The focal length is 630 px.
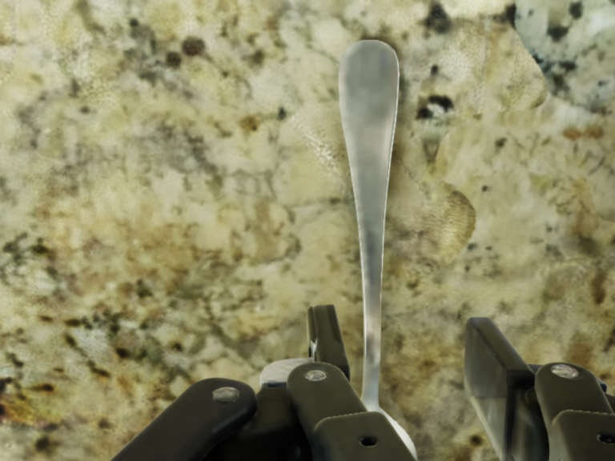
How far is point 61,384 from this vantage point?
0.238m

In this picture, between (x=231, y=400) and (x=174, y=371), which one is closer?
(x=231, y=400)

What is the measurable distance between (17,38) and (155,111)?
4.9 centimetres

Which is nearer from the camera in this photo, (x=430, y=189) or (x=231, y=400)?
(x=231, y=400)

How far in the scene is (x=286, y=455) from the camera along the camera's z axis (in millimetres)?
122

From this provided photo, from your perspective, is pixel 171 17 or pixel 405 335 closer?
pixel 171 17

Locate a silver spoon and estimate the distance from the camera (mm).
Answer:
(372,128), 212 mm

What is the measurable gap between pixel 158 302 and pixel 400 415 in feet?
0.341

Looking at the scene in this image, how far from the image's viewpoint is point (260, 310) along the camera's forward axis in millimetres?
233

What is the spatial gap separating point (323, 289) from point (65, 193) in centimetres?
9.8

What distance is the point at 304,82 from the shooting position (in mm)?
212

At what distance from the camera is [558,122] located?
0.219 meters

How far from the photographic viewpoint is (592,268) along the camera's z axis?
0.768 ft

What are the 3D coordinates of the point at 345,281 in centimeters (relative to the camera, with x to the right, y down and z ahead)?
(1.4, 1.9, 23.1)

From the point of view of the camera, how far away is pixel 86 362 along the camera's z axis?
236mm

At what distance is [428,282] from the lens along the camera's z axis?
23.3 cm

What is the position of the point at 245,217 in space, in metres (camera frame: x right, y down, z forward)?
(-0.022, -0.005, 0.224)
